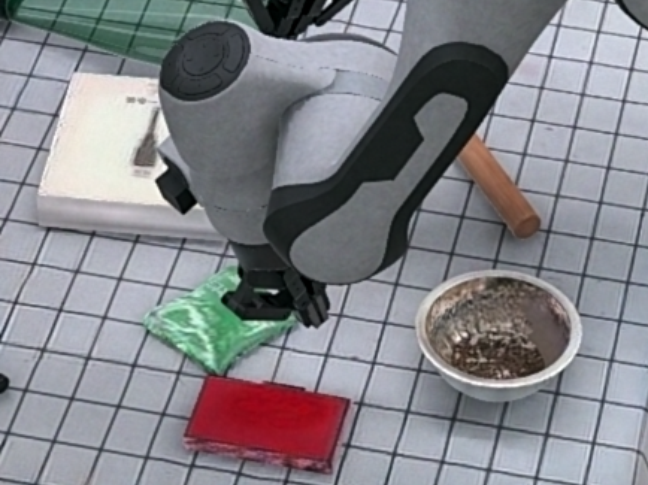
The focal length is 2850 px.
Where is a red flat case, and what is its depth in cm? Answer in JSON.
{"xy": [282, 432], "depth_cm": 224.4}
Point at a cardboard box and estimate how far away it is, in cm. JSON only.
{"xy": [129, 217], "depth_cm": 241.9}
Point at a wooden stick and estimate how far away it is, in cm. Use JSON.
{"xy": [515, 200], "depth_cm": 244.6}
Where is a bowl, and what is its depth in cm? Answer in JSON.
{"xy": [559, 346], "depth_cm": 231.7}
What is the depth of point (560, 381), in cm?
232.0
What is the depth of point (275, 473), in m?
2.23
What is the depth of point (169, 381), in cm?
230.1
